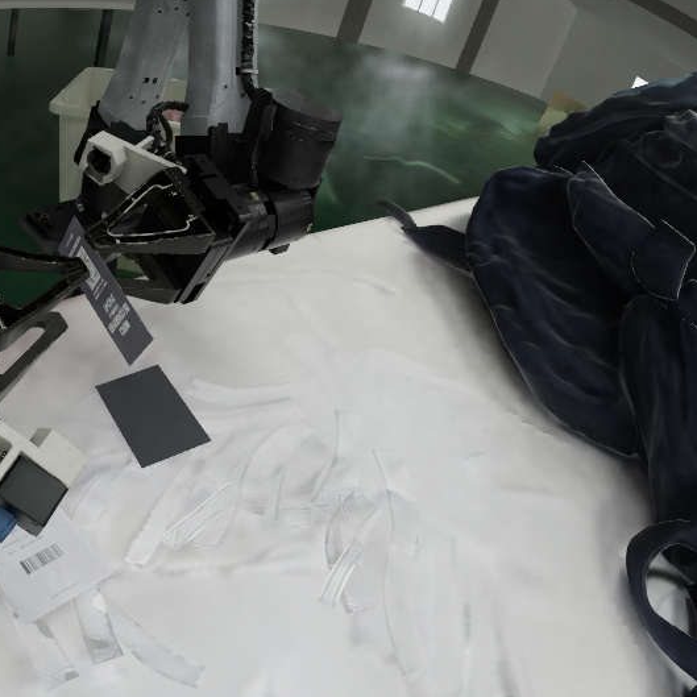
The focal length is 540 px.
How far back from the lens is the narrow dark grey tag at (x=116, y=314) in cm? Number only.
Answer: 29.6
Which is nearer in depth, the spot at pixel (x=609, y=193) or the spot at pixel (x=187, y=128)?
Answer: spot at pixel (x=187, y=128)
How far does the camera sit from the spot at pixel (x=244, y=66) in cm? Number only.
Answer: 40.3
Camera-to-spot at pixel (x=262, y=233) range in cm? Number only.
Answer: 39.5
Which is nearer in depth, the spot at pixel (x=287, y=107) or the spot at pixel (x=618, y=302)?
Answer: spot at pixel (x=287, y=107)
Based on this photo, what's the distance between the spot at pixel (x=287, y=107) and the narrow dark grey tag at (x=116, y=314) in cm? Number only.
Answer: 19.1
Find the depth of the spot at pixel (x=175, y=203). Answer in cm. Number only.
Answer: 33.1
